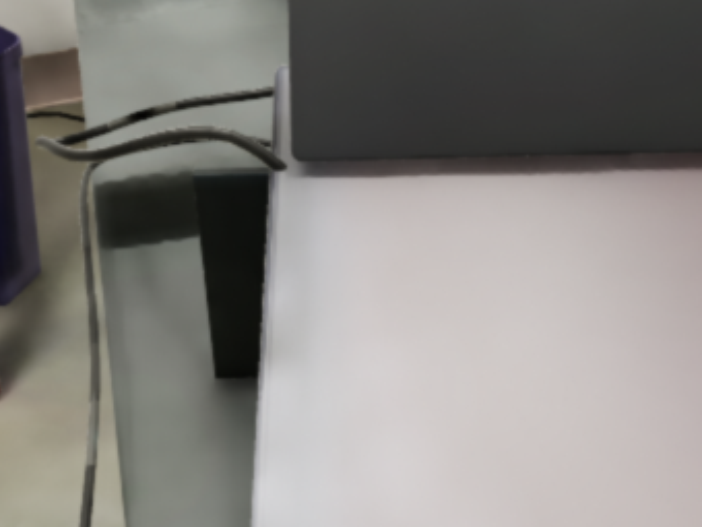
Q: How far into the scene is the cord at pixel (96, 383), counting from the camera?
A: about 50.3 cm
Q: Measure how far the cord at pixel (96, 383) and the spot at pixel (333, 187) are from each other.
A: about 13.9 cm
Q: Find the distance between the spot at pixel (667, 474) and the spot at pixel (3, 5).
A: about 201.0 cm
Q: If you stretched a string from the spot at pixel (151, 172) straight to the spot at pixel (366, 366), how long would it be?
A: about 31.2 cm
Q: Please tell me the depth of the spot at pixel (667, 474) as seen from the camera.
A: about 36.2 cm
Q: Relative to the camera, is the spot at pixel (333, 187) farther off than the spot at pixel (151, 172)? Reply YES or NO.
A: NO
